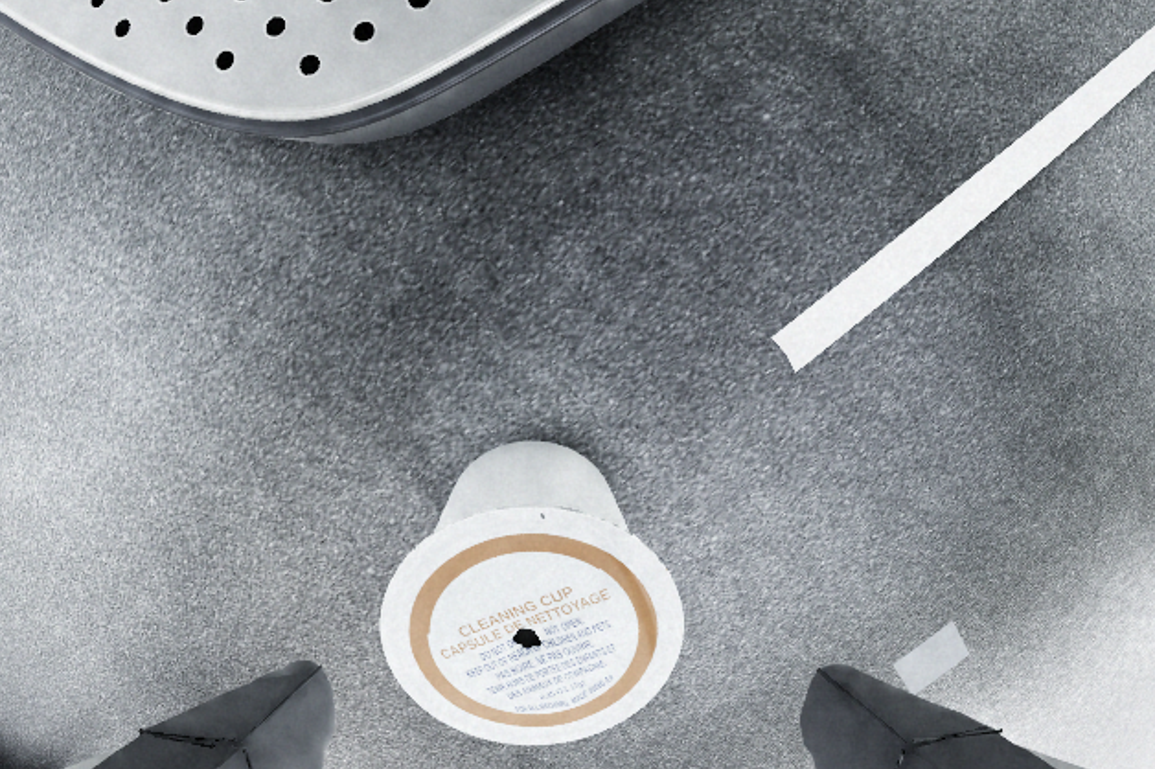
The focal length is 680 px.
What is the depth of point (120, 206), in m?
0.120
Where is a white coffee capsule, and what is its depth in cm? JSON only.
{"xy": [523, 541], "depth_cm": 10.3}
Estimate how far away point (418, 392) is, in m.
0.139
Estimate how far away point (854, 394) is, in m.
0.141
